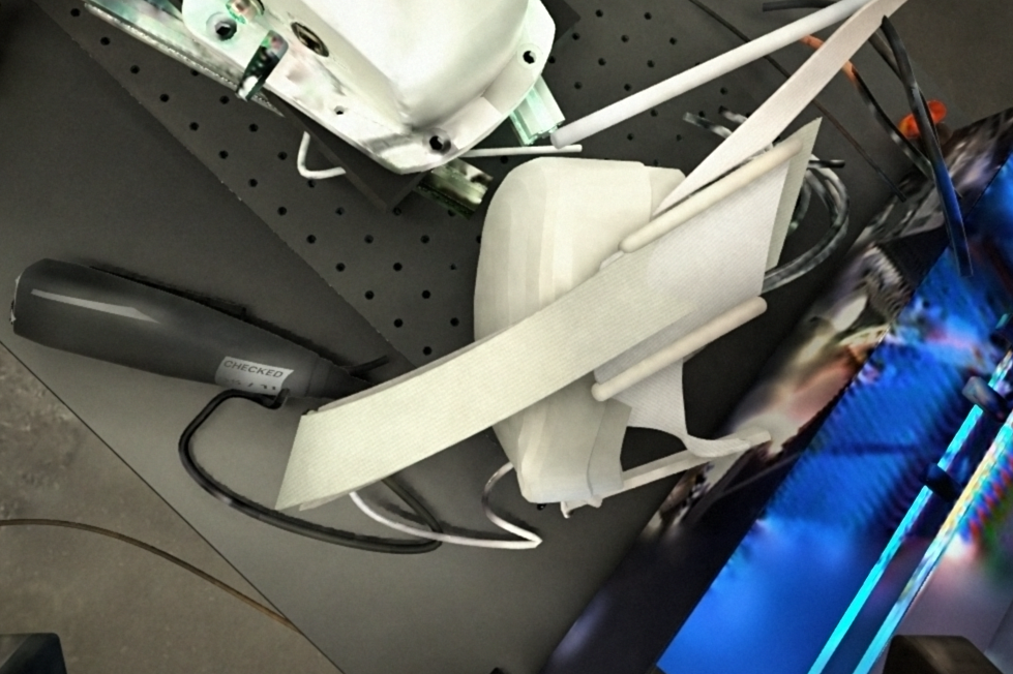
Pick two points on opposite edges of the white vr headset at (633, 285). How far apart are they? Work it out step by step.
Real span: about 19.5 cm
Endpoints: (562, 127), (713, 459)
Span in the image = sqrt((713 - 562)^2 + (459 - 127)^2) = 365 px
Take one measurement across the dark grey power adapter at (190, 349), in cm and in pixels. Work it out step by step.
Real span: about 5.3 cm
Endpoints: (183, 379), (204, 295)
Span in the image = sqrt((204 - 183)^2 + (379 - 295)^2) = 87 px
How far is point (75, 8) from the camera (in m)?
0.387
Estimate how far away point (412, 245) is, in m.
0.399
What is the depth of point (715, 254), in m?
0.316
